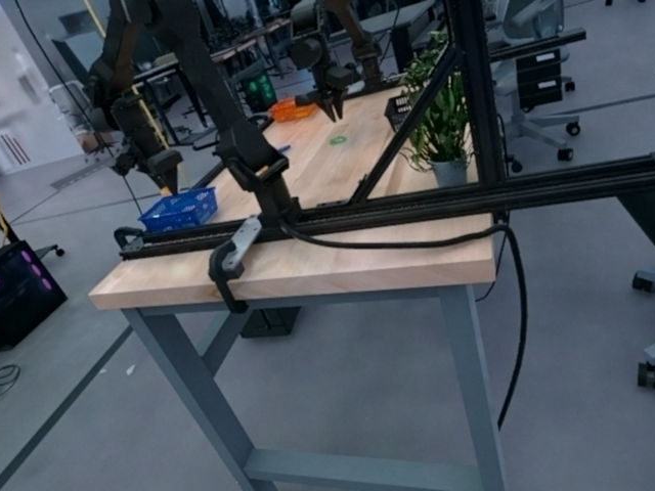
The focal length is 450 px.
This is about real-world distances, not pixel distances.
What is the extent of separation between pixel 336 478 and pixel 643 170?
872 millimetres

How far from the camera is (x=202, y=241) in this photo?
86.3 centimetres

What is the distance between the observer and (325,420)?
1.495 m

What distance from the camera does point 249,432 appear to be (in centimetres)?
155.1

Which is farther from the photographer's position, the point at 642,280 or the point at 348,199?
the point at 642,280

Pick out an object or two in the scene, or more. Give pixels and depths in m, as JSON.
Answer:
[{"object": "orange basket", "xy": [277, 110], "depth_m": 1.541}, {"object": "blue basket", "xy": [149, 222], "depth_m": 1.009}]

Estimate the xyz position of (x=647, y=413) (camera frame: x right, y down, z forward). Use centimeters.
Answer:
(84.1, 44.3, 120.8)

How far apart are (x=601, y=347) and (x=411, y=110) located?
3.802ft

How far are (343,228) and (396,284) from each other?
160 mm

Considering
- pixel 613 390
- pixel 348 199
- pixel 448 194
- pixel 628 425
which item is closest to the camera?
pixel 448 194

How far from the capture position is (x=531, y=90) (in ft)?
4.582

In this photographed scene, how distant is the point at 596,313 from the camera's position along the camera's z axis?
5.045ft

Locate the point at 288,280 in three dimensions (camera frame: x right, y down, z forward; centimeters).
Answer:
(-6.2, 5.5, 70.2)

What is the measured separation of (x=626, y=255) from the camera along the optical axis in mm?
1727

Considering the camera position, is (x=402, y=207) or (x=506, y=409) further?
(x=506, y=409)

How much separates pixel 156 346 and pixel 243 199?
1.226 ft

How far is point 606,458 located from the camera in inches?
45.02

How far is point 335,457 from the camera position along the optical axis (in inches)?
43.05
